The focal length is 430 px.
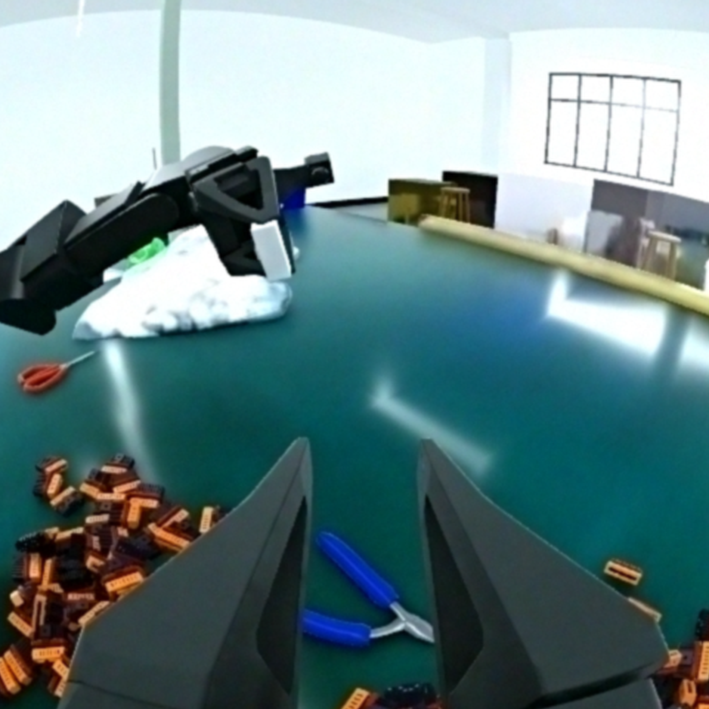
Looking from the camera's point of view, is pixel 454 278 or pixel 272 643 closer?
pixel 272 643

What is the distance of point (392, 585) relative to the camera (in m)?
0.33

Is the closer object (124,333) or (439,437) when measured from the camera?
(439,437)

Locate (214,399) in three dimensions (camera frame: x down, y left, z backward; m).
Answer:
(0.065, 0.202, -0.600)

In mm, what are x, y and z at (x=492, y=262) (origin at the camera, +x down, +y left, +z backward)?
(-286, -426, -1265)

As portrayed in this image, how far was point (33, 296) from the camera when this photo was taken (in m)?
0.42

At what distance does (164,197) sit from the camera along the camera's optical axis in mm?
386

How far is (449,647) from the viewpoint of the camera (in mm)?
79

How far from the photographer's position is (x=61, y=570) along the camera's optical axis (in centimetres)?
29.2

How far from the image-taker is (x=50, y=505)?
1.286 feet

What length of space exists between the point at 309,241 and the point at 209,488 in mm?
1205

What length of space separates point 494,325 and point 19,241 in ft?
2.70

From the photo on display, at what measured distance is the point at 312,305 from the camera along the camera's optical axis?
932 mm

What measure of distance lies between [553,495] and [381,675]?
0.872ft

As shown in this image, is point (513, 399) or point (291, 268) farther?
point (513, 399)

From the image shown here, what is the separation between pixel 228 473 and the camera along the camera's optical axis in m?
0.46

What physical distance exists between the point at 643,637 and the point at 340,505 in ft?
1.34
